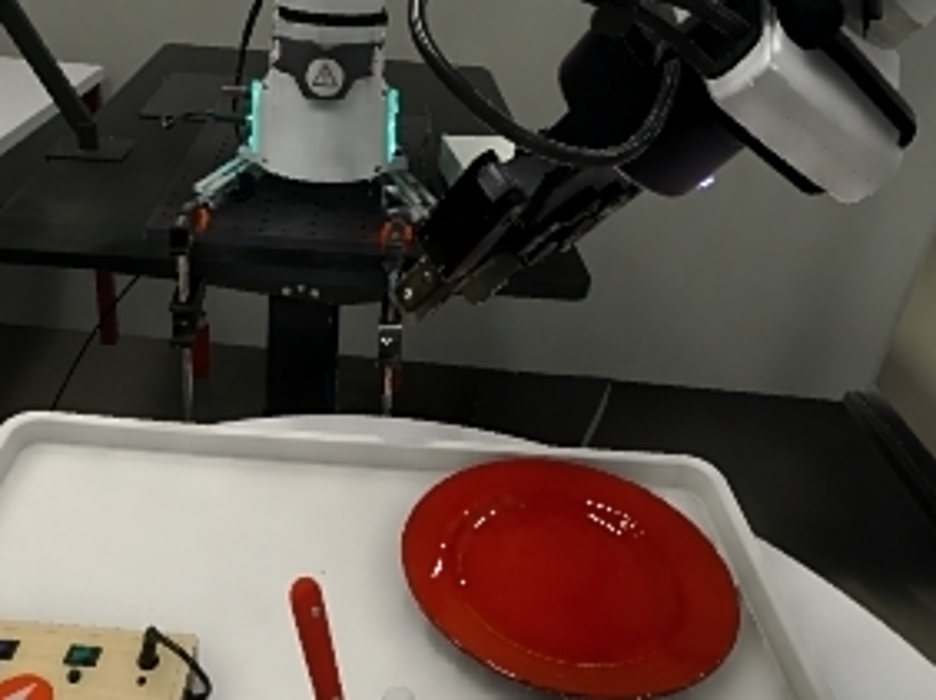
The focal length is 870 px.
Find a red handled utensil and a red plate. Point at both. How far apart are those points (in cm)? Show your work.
Red handled utensil: pixel (313, 625), depth ≈ 44.2 cm
Red plate: pixel (546, 532), depth ≈ 73.9 cm
Gap across the image ≈ 17.7 cm
Depth gap = 73.9 - 44.2 = 29.7 cm
Distance = √(gap across the image² + depth gap²) = √(17.7² + 29.7²) = 34.6 cm
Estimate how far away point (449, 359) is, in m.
2.362
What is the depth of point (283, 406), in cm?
99.8
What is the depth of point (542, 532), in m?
0.738
